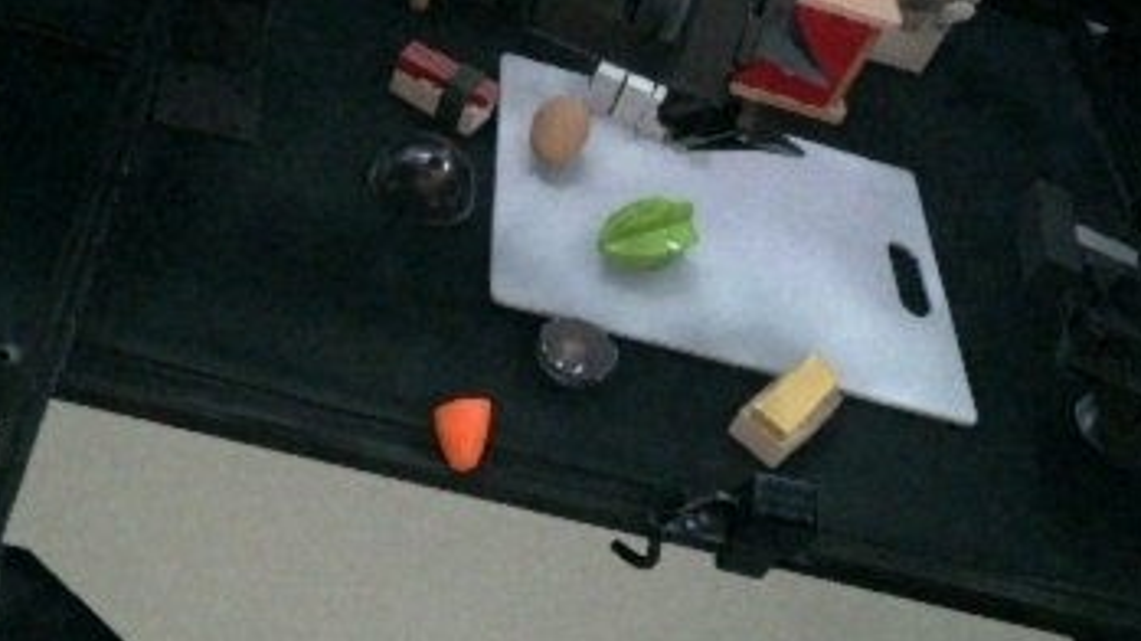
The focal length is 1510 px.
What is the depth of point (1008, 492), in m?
1.016
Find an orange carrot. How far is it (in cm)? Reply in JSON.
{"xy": [452, 423], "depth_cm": 86.9}
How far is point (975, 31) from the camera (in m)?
1.474
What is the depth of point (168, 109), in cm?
101.1
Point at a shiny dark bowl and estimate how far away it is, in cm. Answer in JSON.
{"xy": [436, 178], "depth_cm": 100.6}
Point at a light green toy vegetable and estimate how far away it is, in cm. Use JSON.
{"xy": [642, 237], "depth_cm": 101.9}
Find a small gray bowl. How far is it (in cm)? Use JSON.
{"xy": [583, 364], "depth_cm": 96.5}
